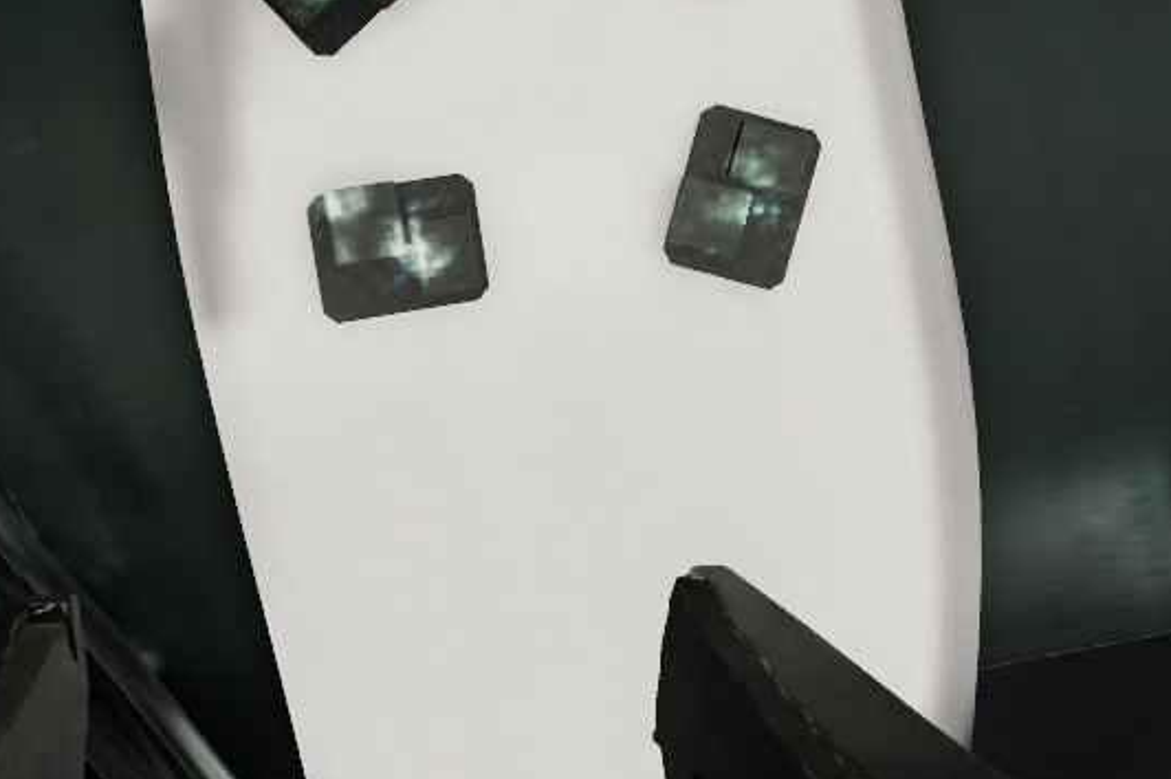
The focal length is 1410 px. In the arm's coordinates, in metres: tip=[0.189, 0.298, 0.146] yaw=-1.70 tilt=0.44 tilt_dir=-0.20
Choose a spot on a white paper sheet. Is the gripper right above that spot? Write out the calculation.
White paper sheet: at (507, 590)
Spot straight below the gripper: (340, 440)
Offset right in the image ≈ 0.021 m
Offset up in the image ≈ -0.019 m
Image right, in the arm's axes = (cos(yaw), sin(yaw)) = (cos(-1.70), sin(-1.70)) = (-0.129, -0.992)
Image up, in the arm's axes = (-sin(yaw), cos(yaw)) = (0.992, -0.129)
Move = offset right · image right + offset up · image up = 0.021 · (-0.129, -0.992) + (-0.019) · (0.992, -0.129) = (-0.022, -0.018) m
Target = tip + move = (0.189, 0.298) + (-0.022, -0.018) = (0.167, 0.280) m
Length of the move = √((-0.022)² + (-0.018)²) = 0.028 m
Lined up (within 0.02 m)? 0.028 ≥ 0.02, so no
